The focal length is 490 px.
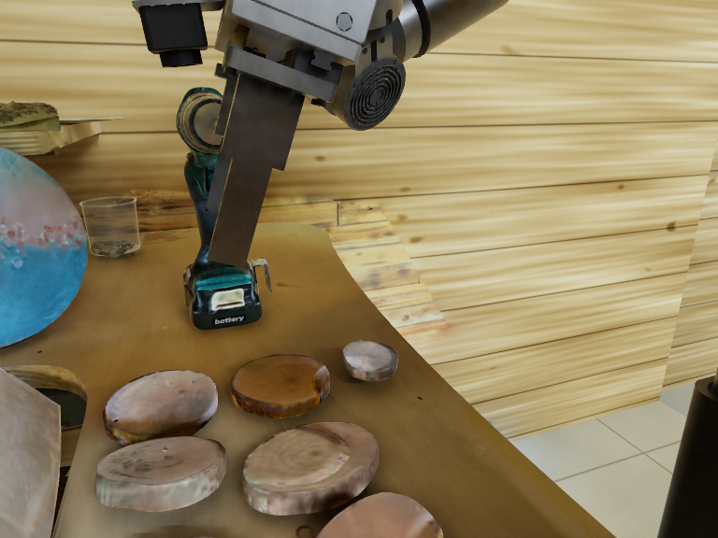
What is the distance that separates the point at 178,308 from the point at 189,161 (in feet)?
0.513

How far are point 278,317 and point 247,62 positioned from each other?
339mm

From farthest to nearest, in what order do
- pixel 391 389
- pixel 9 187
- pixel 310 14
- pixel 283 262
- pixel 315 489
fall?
pixel 283 262 → pixel 9 187 → pixel 391 389 → pixel 315 489 → pixel 310 14

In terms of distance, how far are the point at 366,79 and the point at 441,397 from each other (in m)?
0.272

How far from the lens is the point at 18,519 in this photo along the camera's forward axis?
217mm

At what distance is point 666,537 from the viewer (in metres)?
0.431

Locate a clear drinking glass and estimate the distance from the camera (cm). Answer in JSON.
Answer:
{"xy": [103, 226], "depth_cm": 65.0}

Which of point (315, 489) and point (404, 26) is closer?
point (315, 489)

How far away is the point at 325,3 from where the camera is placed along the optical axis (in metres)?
0.152

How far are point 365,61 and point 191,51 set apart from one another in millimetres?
230

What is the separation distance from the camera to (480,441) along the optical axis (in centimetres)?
29.6

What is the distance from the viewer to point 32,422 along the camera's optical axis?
27.0cm

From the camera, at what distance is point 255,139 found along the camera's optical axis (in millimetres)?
184

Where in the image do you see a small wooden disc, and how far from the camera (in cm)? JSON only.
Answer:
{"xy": [382, 365], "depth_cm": 34.9}

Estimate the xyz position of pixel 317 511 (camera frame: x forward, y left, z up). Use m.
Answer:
(0.237, 0.020, -0.118)

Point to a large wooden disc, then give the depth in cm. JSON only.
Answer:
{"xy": [323, 484], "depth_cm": 24.0}

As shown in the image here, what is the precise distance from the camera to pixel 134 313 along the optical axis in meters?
0.483

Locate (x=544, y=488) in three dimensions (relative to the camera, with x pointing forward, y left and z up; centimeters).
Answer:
(25.9, -9.9, -11.7)

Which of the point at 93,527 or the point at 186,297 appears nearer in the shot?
the point at 93,527

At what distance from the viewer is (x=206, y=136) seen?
326 millimetres
